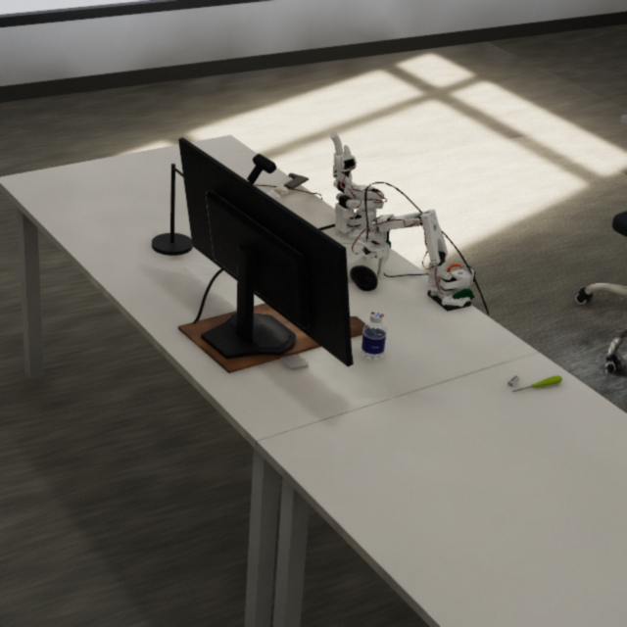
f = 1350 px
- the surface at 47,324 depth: 4.87 m.
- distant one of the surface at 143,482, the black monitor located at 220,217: The surface at 143,482.
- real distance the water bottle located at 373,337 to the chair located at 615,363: 1.68 m.
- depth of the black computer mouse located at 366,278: 3.75 m.
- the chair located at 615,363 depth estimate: 4.79 m.
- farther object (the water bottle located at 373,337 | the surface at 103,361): The surface at 103,361.
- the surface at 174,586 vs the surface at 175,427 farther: The surface at 175,427.
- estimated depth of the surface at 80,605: 3.62 m.
